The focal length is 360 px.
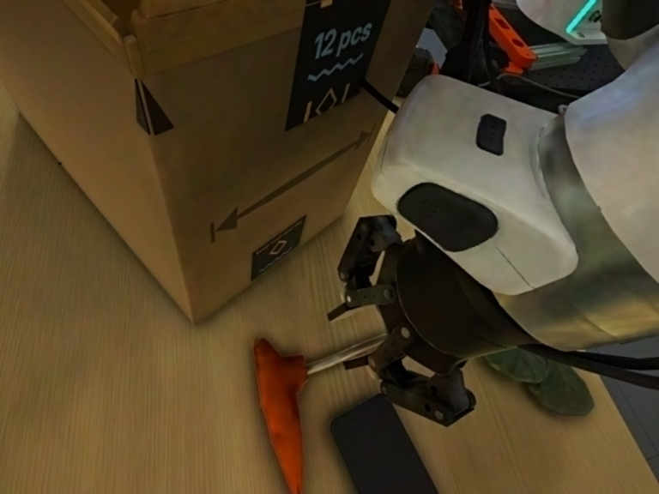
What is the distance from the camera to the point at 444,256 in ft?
0.525

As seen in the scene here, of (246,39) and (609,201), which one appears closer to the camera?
(609,201)

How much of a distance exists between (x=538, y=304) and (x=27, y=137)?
497 mm

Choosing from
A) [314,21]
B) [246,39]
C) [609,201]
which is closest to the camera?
[609,201]

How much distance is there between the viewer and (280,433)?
0.912 feet

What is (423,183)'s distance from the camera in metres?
0.116

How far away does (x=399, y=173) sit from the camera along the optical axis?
0.378 feet

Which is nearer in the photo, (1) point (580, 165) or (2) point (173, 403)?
(1) point (580, 165)

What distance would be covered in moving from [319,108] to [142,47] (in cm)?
11.9

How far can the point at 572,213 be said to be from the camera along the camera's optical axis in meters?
0.108

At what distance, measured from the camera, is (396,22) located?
0.708 ft

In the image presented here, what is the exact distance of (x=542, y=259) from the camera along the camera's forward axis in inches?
4.43

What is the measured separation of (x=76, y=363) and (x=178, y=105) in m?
0.257

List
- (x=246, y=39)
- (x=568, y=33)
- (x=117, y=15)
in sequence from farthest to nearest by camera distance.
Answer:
(x=568, y=33) > (x=117, y=15) > (x=246, y=39)

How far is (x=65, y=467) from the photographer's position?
254mm

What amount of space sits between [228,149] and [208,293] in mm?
148

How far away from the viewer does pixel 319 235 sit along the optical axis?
40.4cm

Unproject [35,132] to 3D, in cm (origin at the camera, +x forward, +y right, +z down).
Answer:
(39.2, -32.2, -12.5)

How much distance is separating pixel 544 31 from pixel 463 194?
861 millimetres

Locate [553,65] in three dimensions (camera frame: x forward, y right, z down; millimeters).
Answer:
(661, 412, -335)

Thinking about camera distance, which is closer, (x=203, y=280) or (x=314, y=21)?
(x=314, y=21)

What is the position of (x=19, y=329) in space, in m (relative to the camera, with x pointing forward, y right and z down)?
(0.292, -0.253, 0.067)

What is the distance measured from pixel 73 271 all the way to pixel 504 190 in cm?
35.9
